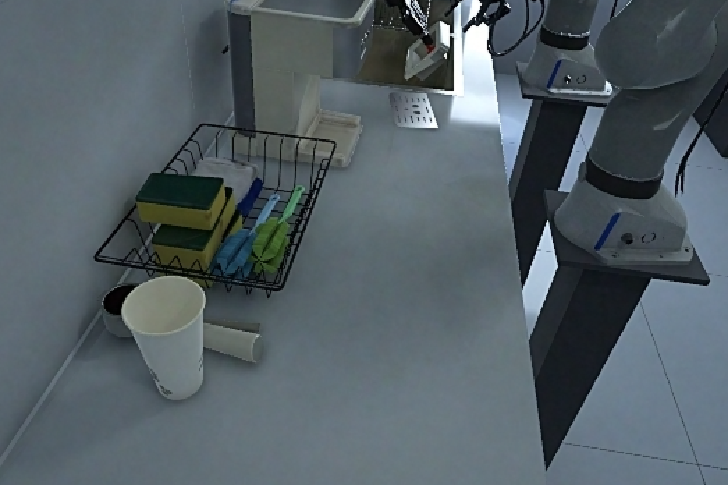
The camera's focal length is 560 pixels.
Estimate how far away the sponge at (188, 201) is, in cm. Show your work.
True size ≈ 11.6 cm
Edge pixels: (135, 197), (223, 204)
Size in the image = √((223 - 135)² + (204 - 197)²) = 88 px
Depth = focal length · true size / size in the image = 560 · 11.6 / 88 = 73.8 cm
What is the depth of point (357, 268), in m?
0.856
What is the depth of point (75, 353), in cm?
70.2
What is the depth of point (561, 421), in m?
1.230
